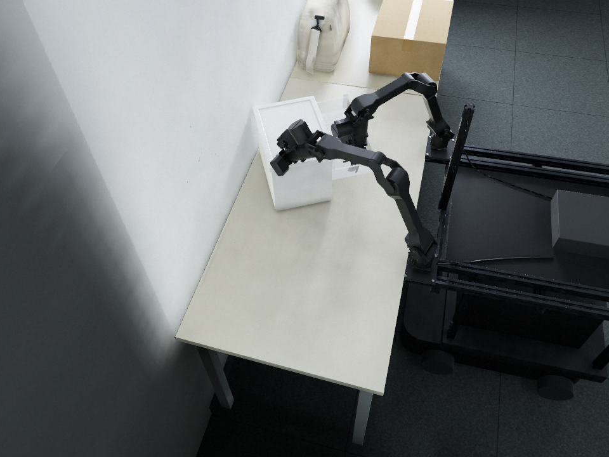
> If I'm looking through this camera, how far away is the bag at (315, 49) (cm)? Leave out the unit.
249
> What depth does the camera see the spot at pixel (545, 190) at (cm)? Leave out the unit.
211
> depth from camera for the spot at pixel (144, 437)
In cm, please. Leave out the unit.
167
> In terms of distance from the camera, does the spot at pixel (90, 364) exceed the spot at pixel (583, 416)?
Nope.
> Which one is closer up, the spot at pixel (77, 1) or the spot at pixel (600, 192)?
spot at pixel (77, 1)
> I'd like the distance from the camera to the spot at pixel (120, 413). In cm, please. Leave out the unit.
147
